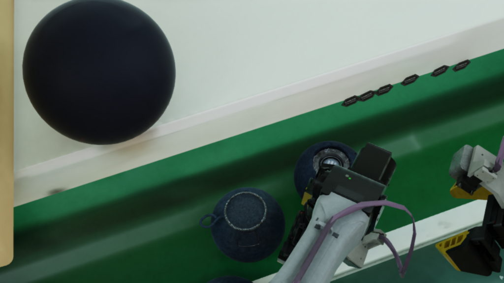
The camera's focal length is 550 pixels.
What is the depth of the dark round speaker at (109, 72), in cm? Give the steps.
Real span ~ 12.1 cm
Edges: (22, 72), (175, 72)
Span in pixels = 175 - 22 = 153 px
Depth = focal length * real span / span in pixels = 550 * 12.1 / 153 = 43.5 cm
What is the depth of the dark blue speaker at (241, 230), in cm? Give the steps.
Real span ~ 12.8 cm
Edges: (221, 251), (274, 198)
Span in pixels = sqrt((274 - 221)**2 + (251 - 198)**2) = 75 px
Depth = focal length * real span / span in pixels = 550 * 12.8 / 75 = 93.9 cm
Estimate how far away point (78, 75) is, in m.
0.42
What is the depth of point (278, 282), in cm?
54.5
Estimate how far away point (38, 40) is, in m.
0.43
